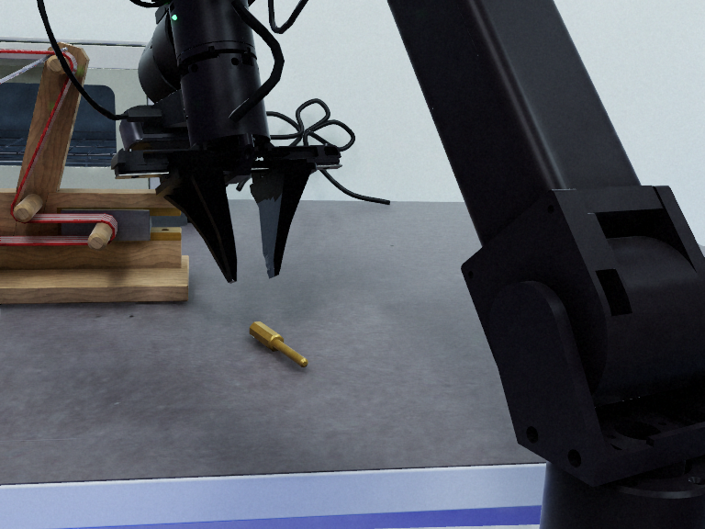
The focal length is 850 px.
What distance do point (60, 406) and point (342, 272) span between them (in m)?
0.358

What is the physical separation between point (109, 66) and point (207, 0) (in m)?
0.342

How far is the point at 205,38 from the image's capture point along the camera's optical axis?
58.8 centimetres

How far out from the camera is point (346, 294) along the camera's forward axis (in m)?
0.721

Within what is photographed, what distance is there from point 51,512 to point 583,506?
0.247 metres

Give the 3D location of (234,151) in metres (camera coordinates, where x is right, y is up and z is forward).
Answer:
(-0.082, 0.079, 0.593)

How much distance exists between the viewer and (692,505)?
0.929 feet

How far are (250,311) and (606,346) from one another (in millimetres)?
421

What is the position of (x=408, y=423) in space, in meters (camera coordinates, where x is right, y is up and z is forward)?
(0.031, -0.088, 0.473)

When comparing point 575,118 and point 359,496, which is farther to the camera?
point 359,496

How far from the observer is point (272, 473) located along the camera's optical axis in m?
0.413

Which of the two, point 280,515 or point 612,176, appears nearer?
point 612,176

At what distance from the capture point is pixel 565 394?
0.279 metres

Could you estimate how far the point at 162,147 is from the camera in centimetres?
64.8

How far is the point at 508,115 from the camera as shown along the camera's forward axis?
1.034 ft

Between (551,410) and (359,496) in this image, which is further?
(359,496)

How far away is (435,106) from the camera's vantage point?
1.154 feet
